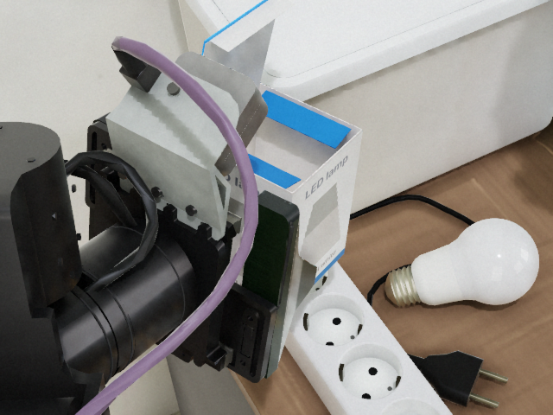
[request] Is distance camera to the white light bulb located at <475, 266> smaller than 30 cm?
Options: Yes | No
[reply] No
[request] how far is the white light bulb located at <475, 266> from the black power plug located at <448, 373> in real life
Options: 4.2 cm | 11.9 cm | 7.1 cm | 2.5 cm
[reply] 7.1 cm
[request] Does the camera see the black power plug located at <448, 373> at a greater distance than pixel <137, 267>?
Options: No | Yes
[reply] Yes
[request] Which is the closer of the two, pixel <220, 322> or the black cord located at <438, 205>?
Options: pixel <220, 322> | the black cord located at <438, 205>
[reply] pixel <220, 322>
[request] hey which is further back, pixel <30, 246> or pixel <521, 124>
Options: pixel <521, 124> | pixel <30, 246>
[reply] pixel <521, 124>
[request] what depth is pixel <514, 211> at
Options: 12.8 cm | 42.3 cm | 76.8 cm | 23.3 cm
[reply] 76.8 cm
[request] Camera distance of pixel <144, 68>?
Options: 27.8 cm | 45.5 cm
[reply] 45.5 cm
